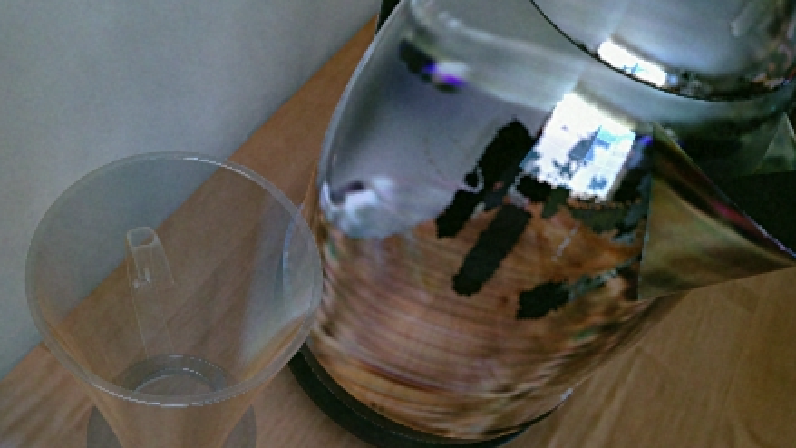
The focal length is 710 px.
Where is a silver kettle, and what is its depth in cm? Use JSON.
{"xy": [494, 185], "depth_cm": 18.9}
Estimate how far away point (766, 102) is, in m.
0.17
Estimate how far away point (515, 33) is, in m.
0.17
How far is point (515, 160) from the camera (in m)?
0.18
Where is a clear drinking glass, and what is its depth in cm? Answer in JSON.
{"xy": [173, 390], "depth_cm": 28.8}
